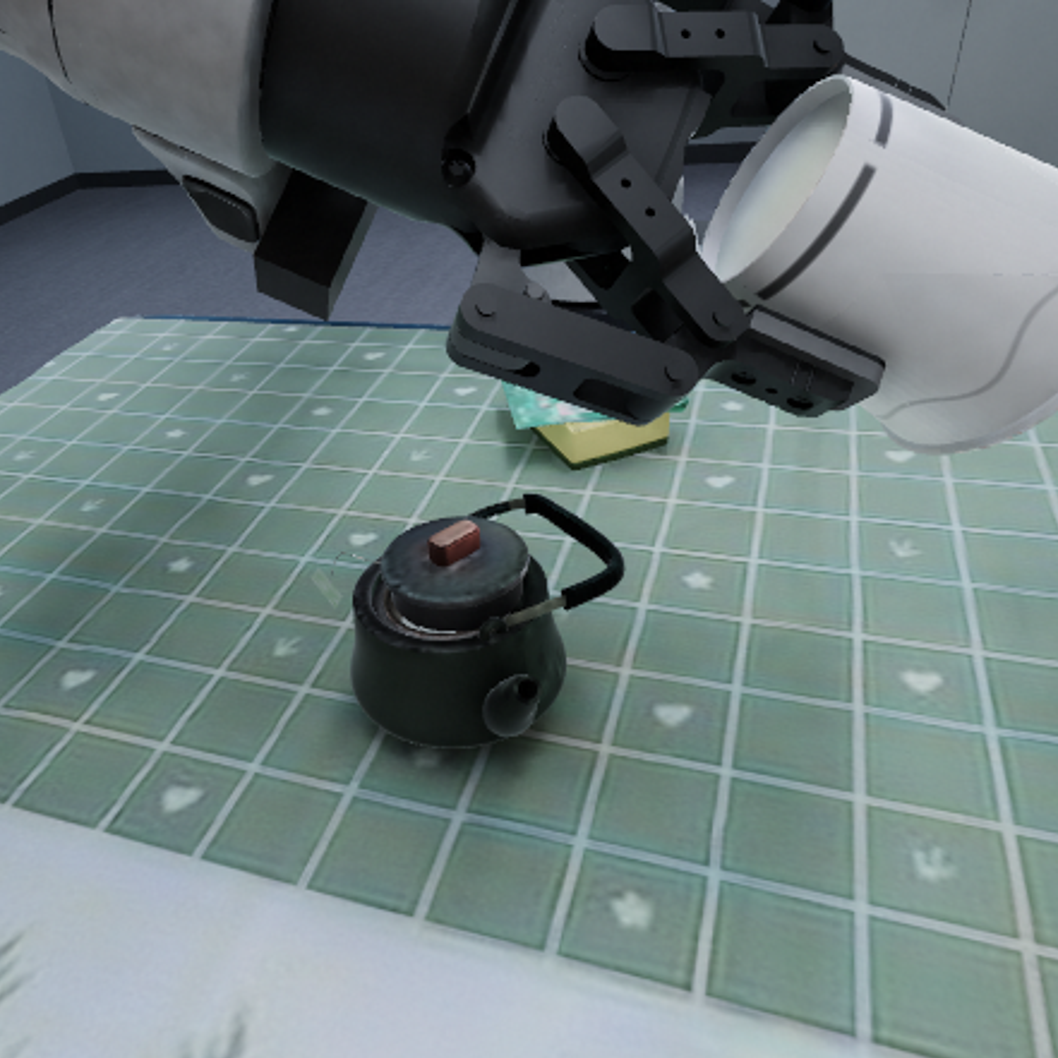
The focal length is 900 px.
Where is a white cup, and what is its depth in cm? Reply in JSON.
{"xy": [869, 181], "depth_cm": 20.2}
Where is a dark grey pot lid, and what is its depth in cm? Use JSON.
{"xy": [454, 564], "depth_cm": 36.1}
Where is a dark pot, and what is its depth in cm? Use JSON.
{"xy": [493, 687], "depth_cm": 35.5}
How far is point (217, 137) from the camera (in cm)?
22.2
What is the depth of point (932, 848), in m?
0.32
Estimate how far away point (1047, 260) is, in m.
0.20
